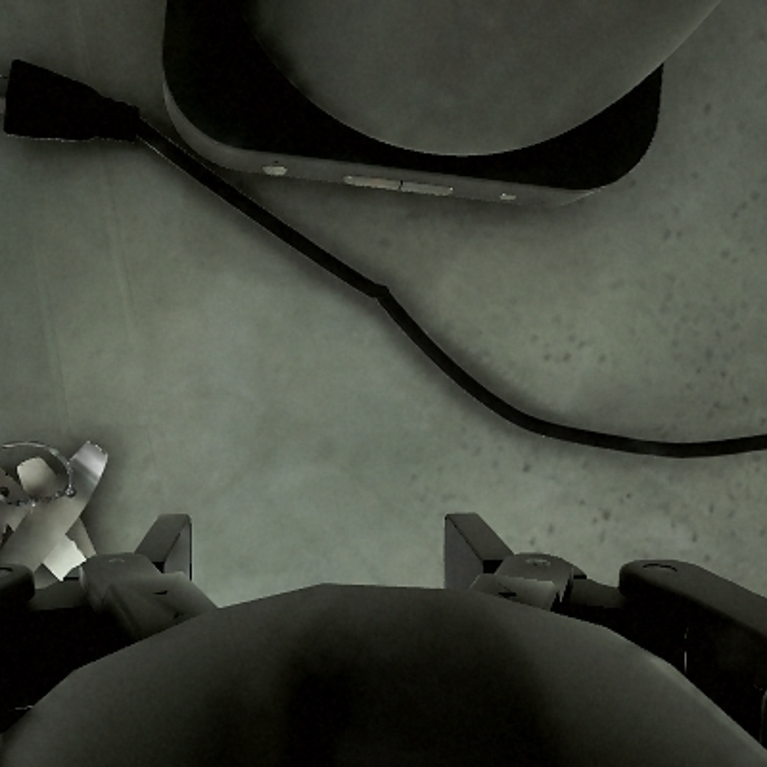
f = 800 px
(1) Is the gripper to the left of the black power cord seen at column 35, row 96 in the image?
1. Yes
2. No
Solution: 2.
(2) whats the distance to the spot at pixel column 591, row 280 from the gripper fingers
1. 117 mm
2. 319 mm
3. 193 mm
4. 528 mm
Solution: 3.
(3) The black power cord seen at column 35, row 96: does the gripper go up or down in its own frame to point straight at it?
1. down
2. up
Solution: 2.
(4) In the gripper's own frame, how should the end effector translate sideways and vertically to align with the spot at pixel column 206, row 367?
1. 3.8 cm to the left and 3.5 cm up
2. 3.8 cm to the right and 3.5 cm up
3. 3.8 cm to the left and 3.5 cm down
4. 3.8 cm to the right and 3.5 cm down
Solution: 1.
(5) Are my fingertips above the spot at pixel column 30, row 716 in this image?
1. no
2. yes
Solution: 2.
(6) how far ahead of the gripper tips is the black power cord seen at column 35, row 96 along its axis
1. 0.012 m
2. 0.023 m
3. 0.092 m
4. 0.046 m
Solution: 3.
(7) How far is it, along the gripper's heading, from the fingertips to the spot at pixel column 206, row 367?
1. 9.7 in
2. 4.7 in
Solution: 2.
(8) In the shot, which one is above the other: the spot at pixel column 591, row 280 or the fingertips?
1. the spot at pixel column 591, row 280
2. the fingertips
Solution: 1.
